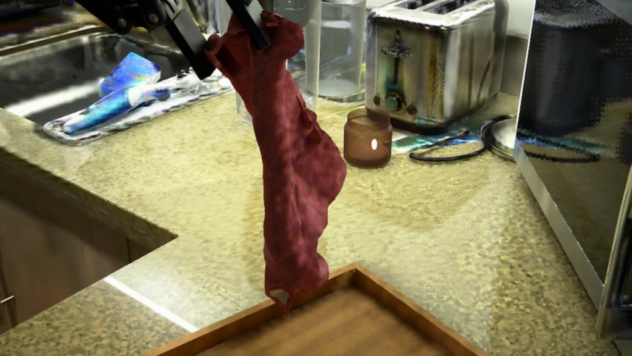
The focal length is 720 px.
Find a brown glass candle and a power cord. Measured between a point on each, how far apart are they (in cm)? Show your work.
Brown glass candle: at (362, 139), depth ≈ 90.6 cm
Power cord: at (423, 159), depth ≈ 93.7 cm
Difference across the image ≈ 8.5 cm
Depth difference = 93.7 - 90.6 = 3.1 cm
Total distance = √(difference across the image² + depth difference²) = √(8.5² + 3.1²) = 9.0 cm
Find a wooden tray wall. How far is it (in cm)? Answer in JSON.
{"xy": [202, 341], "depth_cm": 59.9}
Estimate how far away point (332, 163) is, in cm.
57.1
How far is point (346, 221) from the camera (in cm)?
80.9
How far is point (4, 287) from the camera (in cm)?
123.4
